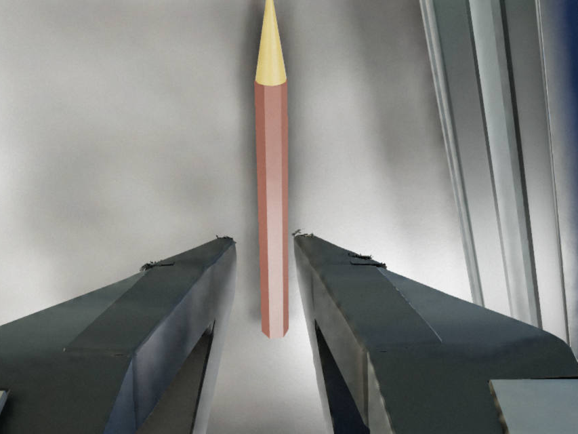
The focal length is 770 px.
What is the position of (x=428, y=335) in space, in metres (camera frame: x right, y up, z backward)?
(0.017, -0.015, -0.095)

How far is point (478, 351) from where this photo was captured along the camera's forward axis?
9.1cm

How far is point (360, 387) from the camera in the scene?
0.10 metres

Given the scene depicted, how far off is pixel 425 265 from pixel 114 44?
94 millimetres

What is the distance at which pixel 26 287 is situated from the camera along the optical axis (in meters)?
0.20

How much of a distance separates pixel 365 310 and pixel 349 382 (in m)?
0.01

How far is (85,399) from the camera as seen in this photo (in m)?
0.09

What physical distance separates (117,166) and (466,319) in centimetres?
10.6

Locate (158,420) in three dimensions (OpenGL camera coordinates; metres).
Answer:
(-0.022, -0.035, -0.132)

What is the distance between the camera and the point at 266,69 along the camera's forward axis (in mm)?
163

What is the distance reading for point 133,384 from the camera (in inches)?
3.63

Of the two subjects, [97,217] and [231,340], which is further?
[231,340]

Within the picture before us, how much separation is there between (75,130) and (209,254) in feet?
0.17

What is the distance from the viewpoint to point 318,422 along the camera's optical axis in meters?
0.23

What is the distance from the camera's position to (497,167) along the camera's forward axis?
168 mm

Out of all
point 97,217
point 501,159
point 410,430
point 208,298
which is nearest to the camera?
point 410,430

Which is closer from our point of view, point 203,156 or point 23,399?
point 23,399

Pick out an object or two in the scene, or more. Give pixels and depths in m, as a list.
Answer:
- pencil (274, 278): 0.193 m
